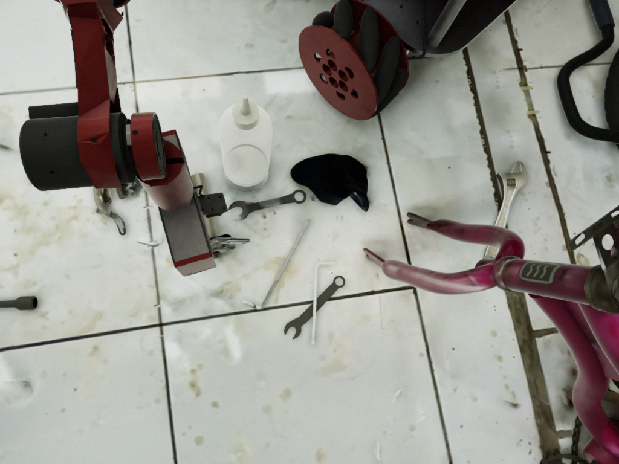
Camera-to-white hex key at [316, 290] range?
780mm

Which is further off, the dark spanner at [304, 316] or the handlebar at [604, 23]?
the handlebar

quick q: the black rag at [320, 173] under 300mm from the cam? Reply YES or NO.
NO

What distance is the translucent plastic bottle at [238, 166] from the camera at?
694mm

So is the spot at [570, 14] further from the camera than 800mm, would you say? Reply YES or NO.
YES

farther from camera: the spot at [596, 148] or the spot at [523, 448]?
the spot at [596, 148]

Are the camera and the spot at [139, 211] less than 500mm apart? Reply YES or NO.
NO

